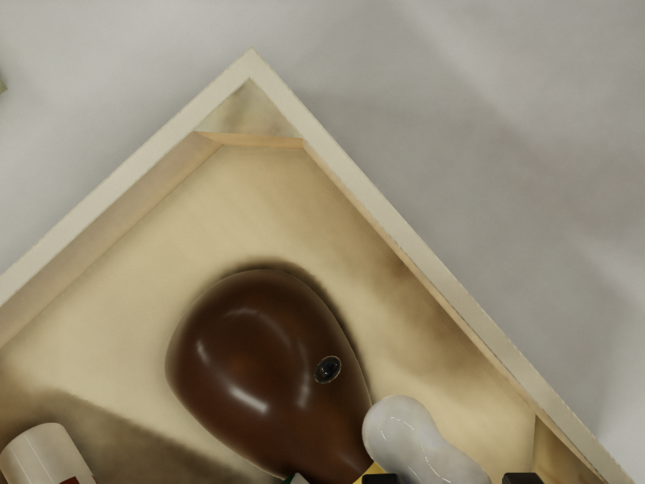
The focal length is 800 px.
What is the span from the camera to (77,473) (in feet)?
0.633

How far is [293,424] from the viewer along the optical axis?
0.630ft

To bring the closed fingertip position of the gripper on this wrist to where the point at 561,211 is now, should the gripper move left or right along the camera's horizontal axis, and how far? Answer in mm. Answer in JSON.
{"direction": "right", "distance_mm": 38}

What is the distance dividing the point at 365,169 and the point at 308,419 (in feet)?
0.218

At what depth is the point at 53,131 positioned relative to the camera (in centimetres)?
21.0

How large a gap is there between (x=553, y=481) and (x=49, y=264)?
0.423ft

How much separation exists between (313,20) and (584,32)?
0.071 meters

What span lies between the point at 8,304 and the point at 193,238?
6.0cm

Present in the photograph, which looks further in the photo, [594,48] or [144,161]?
[594,48]

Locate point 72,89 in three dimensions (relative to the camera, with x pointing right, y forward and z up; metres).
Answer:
(-0.066, 0.209, 0.040)

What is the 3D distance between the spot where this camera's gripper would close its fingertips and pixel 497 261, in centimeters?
7.6

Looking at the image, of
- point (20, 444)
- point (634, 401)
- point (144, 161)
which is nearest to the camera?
point (144, 161)

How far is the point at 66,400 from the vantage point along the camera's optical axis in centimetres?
20.9

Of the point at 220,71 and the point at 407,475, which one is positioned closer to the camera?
the point at 407,475

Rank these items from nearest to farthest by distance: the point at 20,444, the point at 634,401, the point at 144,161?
the point at 144,161 < the point at 20,444 < the point at 634,401

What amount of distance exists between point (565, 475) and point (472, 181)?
7.7 centimetres

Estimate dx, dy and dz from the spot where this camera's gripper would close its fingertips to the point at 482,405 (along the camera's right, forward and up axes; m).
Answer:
(0.017, 0.049, 0.013)

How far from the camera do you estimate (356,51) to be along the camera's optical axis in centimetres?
21.0

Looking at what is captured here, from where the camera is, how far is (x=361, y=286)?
209 millimetres

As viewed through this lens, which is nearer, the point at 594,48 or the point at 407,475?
the point at 407,475

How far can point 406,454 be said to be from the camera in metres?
0.161

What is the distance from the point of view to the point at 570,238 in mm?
214

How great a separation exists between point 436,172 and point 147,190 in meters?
0.079

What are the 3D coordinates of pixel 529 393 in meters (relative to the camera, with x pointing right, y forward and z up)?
(0.040, 0.154, -0.029)

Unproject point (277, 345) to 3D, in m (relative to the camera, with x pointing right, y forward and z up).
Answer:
(-0.011, 0.191, -0.025)

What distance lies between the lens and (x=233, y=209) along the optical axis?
0.207m
